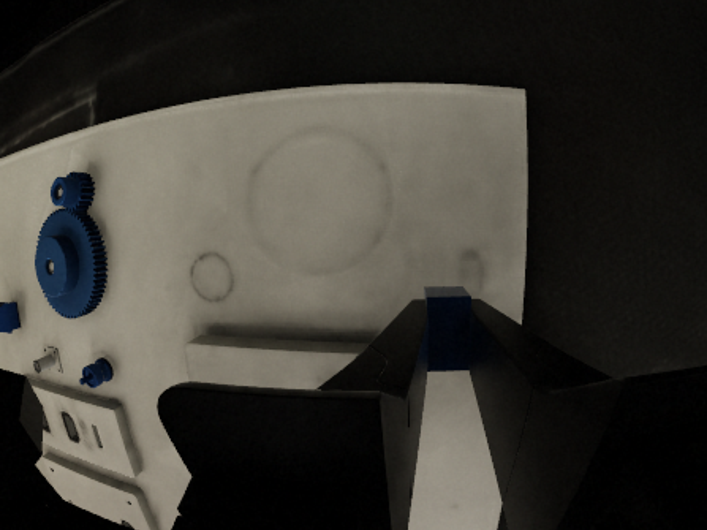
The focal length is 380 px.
### what sideways move puts the gripper in line with the large blue gear near (73, 257), in millimetres? Digits only. Use signs: + is right.
-185

### For the fingers to point straight at the short blue cylinder near (100, 366), how much horizontal and vertical travel is needed, in millimetres? Digits only. Use signs: + is right and down.
-183, +56

### Say how far the tool tip is from the small blue gear near (79, 189). Use millimetres. Digits only.
193

### What vertical correction in the tool frame aligns the tool tip with the large blue gear near (73, 257), in millimetres? Digits only. Positive means down.
-6

### How far in front of the tool tip does the short blue cylinder near (100, 366) sit along the gripper's pointing direction, ignoring sideways offset, in millimetres? Digits only.
29

